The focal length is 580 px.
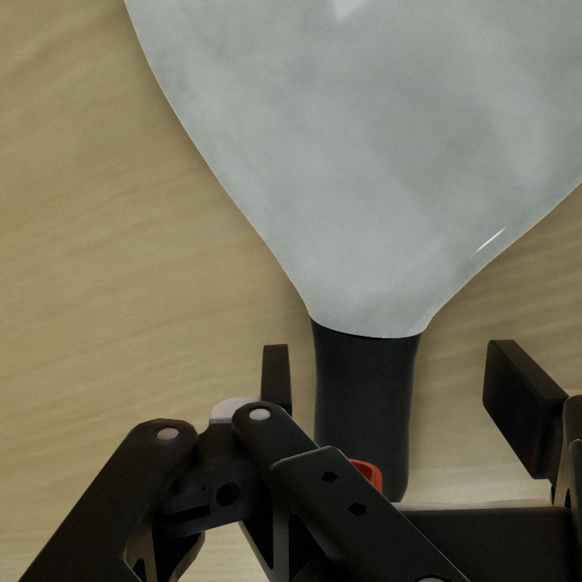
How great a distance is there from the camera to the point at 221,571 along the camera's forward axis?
0.32 metres

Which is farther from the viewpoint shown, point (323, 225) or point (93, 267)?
point (93, 267)

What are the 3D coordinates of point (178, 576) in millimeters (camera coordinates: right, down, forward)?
(-22, 56, 114)

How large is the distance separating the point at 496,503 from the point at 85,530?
6.8 cm

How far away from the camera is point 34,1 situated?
18.0cm

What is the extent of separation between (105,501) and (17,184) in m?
0.16

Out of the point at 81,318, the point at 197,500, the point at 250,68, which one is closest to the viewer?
the point at 197,500

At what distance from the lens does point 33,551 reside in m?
0.37

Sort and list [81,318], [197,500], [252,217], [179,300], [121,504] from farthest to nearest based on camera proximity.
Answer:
[81,318]
[179,300]
[252,217]
[197,500]
[121,504]

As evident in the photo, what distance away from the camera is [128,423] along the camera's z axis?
0.910 ft

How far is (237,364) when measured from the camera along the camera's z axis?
237mm

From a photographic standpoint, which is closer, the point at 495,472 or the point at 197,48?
the point at 197,48

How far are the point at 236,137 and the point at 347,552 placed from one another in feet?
0.34

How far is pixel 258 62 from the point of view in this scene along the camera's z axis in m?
0.14

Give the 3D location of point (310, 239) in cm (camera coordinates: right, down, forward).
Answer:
(0.5, -1.4, 15.7)

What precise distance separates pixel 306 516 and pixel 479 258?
0.281 feet

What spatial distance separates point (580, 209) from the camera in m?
0.17

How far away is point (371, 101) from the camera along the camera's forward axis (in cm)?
13.5

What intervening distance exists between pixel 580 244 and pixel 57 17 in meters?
0.17

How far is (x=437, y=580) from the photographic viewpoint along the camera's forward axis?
0.07 meters

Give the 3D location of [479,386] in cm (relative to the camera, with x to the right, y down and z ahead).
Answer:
(6.8, 3.4, 21.0)

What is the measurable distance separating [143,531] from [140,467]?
0.041ft
